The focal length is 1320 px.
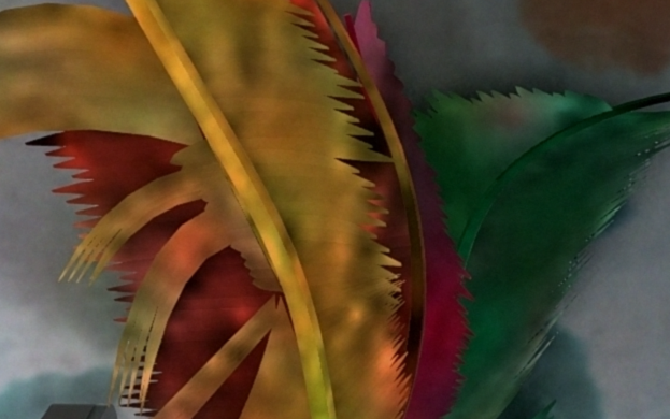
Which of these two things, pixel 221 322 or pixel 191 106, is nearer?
pixel 191 106

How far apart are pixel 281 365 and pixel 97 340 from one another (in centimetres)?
6.3

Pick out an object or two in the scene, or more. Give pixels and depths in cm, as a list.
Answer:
- colourful feather toy [361, 337]: 14.3 cm

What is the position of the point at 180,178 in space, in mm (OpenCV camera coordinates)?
(-15, -3, 128)

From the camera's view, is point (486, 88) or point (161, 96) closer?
point (161, 96)

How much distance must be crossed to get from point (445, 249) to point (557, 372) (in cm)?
4.7

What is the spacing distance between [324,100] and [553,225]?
0.053 metres

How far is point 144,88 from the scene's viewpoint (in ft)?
0.407

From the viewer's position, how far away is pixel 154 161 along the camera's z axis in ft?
0.445

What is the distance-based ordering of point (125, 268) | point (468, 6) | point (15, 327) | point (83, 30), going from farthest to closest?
point (15, 327), point (468, 6), point (125, 268), point (83, 30)

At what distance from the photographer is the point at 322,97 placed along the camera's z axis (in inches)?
5.08

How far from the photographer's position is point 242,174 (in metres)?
0.127

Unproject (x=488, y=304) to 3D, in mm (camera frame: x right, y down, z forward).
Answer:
(21, 13, 177)

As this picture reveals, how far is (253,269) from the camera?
0.134 m

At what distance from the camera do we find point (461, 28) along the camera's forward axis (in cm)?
17.4

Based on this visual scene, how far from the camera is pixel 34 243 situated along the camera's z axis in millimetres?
190

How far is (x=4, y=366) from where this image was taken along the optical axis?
0.199 metres

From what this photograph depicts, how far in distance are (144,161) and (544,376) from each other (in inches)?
3.39
